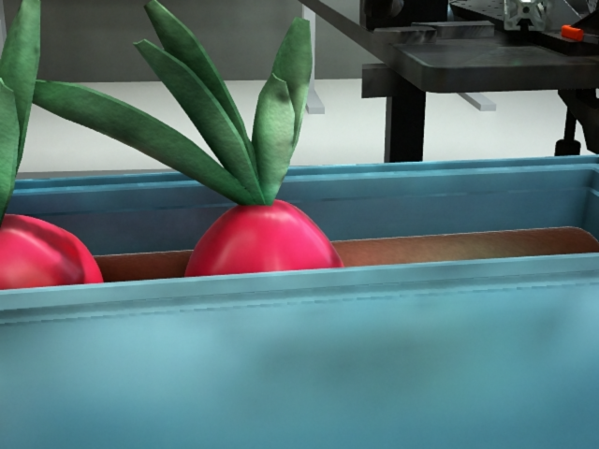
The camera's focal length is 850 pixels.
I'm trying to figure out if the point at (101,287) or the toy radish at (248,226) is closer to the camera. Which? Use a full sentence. Between the point at (101,287) and the toy radish at (248,226), the lens is nearest to the point at (101,287).
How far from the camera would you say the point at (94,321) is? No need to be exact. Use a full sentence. From the lens, the point at (94,321) is about 0.23 m away.
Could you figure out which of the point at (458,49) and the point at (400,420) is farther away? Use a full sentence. Of the two, the point at (458,49) and the point at (400,420), the farther is the point at (458,49).
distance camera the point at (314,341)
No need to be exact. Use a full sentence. From the viewpoint of this photo, the point at (314,341) is 0.24 m away.
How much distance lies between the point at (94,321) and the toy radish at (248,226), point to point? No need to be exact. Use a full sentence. The Euclidean distance from the point at (94,321) to the toy radish at (248,226) measures 0.06 m.
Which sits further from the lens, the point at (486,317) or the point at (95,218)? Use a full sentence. Between the point at (95,218) and the point at (486,317), the more distant from the lens is the point at (95,218).
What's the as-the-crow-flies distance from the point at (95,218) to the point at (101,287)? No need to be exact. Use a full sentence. The distance of the point at (95,218) from the point at (101,287) is about 0.09 m.
